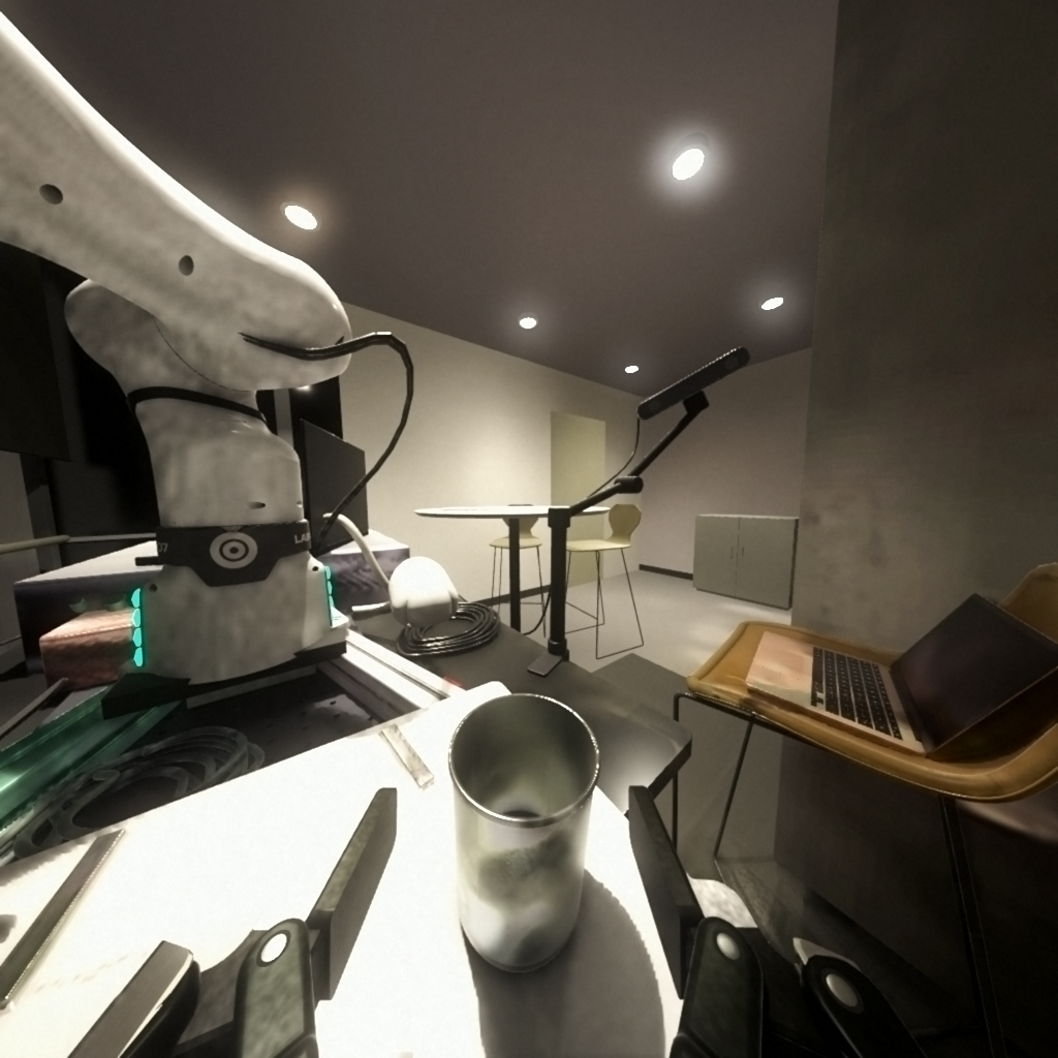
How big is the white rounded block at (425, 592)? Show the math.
Real size ≈ 11.6 cm
Endpoints: (388, 592), (456, 592)
Size in the image = 456 - 388 = 68 px
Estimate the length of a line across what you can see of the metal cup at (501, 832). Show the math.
Real size ≈ 5.1 cm
Endpoints: (454, 832), (588, 832)
Size in the image = 588 - 454 = 134 px
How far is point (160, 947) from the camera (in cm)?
6.5
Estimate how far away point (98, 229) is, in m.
0.197
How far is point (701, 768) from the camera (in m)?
1.264
